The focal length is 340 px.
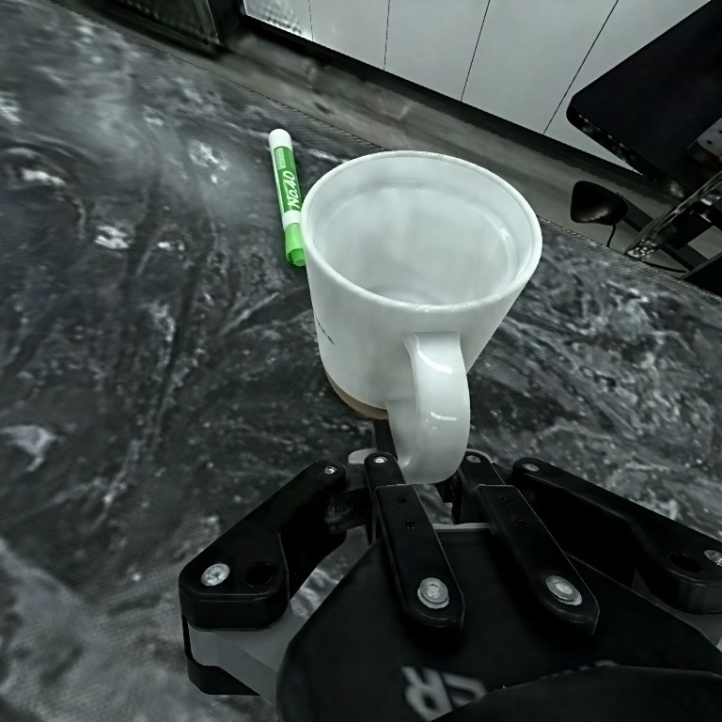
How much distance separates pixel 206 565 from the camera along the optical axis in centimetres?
7.5

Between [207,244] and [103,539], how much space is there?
201 mm

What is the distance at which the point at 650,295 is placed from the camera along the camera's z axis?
24.9 cm

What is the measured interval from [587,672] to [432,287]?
7.03 inches

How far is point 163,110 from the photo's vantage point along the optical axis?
0.297m

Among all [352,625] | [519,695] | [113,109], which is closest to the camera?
[519,695]

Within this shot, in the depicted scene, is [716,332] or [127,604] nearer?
[127,604]

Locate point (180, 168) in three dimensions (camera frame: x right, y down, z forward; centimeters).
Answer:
(-14.8, -15.8, 27.6)

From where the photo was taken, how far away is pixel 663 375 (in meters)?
0.229

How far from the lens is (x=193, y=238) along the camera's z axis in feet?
0.837

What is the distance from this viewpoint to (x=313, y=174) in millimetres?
278

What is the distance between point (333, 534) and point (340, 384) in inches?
2.91

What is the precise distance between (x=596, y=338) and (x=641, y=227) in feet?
5.287

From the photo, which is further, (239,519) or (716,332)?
(716,332)

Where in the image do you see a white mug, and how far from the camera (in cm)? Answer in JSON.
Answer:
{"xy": [387, 334], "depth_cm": 11.4}

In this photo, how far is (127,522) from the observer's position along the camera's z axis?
19.3cm

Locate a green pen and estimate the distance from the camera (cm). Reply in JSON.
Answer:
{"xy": [289, 203], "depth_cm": 24.6}

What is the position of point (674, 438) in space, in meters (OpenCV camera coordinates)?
(0.201, 0.050, 0.215)

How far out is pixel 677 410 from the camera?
0.221 metres
